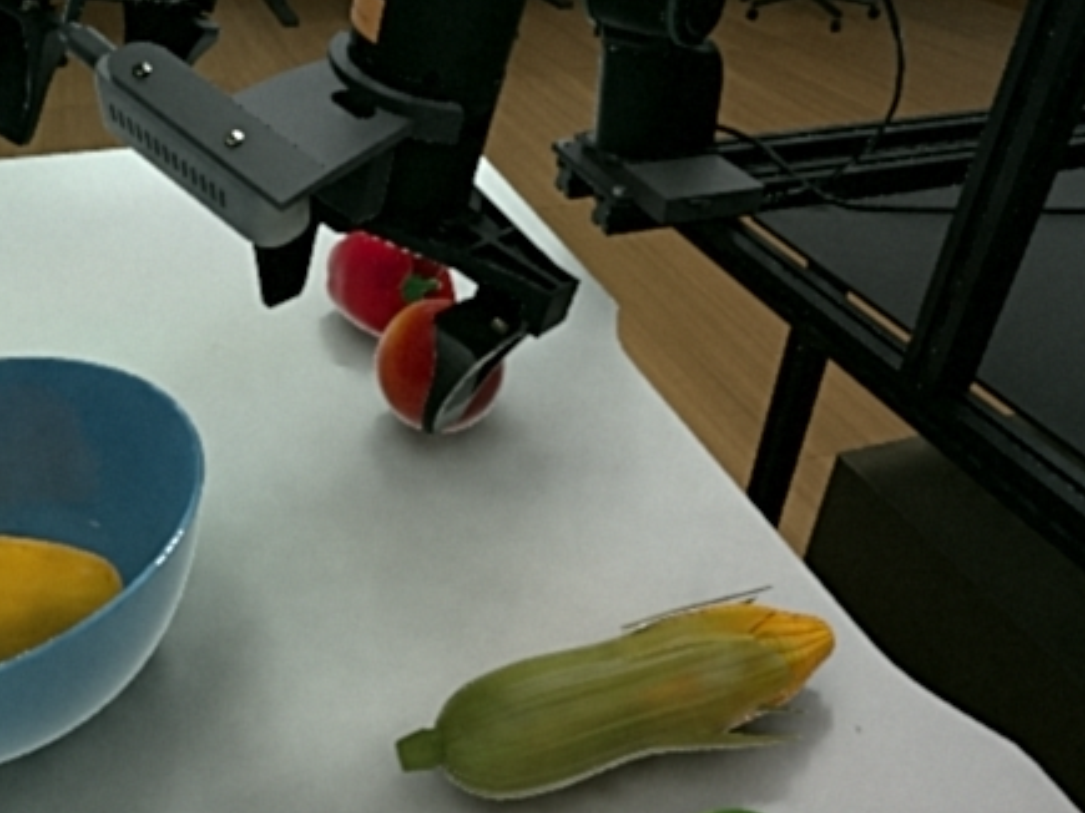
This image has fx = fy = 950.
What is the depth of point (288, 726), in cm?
41.1
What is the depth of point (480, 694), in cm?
37.4
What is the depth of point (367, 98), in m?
0.318
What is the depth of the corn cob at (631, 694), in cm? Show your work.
Physical span ~ 19.2 cm
Endpoints: (394, 744), (832, 652)
Span in the image = sqrt((832 - 394)**2 + (744 - 652)**2) = 448 px
Distance = focal length * physical span / span in the image = 950 * 19.2 / 448 = 40.7 cm
